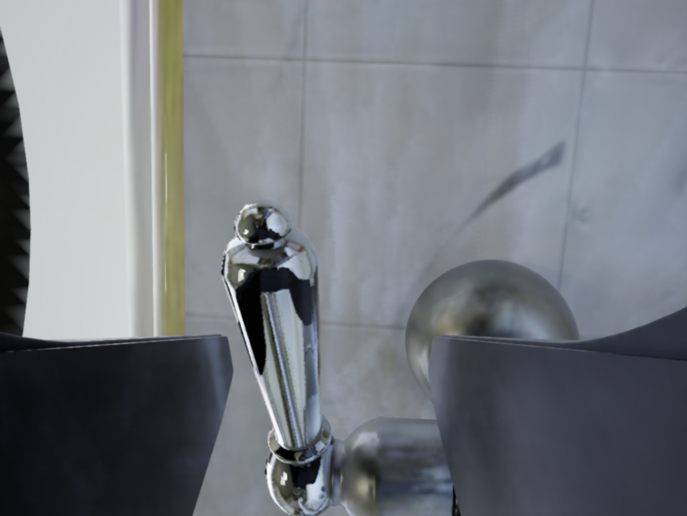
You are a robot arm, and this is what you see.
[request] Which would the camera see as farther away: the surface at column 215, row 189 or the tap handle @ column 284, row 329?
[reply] surface at column 215, row 189
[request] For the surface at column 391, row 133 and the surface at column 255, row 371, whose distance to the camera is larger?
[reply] surface at column 391, row 133
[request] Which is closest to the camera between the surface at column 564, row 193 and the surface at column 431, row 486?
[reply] surface at column 431, row 486
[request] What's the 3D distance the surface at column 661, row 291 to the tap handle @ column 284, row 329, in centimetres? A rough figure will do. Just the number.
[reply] 18
